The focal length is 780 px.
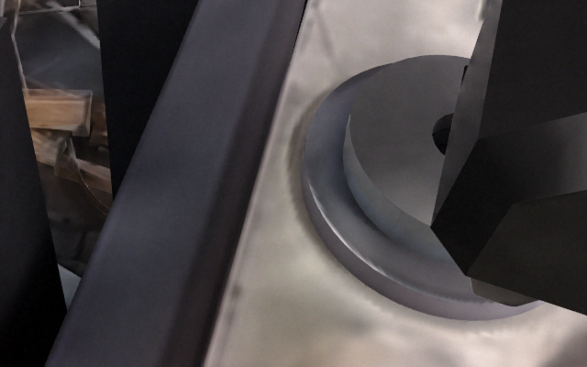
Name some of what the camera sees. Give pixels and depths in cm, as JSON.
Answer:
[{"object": "grey metal ring", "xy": [396, 234], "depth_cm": 23.5}]

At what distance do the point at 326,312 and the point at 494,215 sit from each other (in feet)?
0.482

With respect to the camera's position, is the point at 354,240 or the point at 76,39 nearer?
the point at 354,240

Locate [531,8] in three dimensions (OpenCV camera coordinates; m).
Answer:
(0.030, -0.022, 0.099)

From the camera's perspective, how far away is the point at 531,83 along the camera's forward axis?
89 mm

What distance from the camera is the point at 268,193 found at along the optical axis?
10.03 inches

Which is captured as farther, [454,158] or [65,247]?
[65,247]

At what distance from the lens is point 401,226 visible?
23.0 cm

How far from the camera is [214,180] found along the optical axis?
28.7 cm

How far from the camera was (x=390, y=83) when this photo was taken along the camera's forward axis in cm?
25.5

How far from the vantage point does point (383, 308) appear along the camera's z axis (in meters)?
0.235

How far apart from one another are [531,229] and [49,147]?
1241 mm

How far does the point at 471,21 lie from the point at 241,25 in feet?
0.322

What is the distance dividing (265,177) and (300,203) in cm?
1.5

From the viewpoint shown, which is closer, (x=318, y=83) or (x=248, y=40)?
(x=318, y=83)

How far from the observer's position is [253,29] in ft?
1.107

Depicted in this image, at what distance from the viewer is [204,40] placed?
0.345 m

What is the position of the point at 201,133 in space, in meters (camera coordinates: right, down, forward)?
(-0.036, -0.019, 0.303)
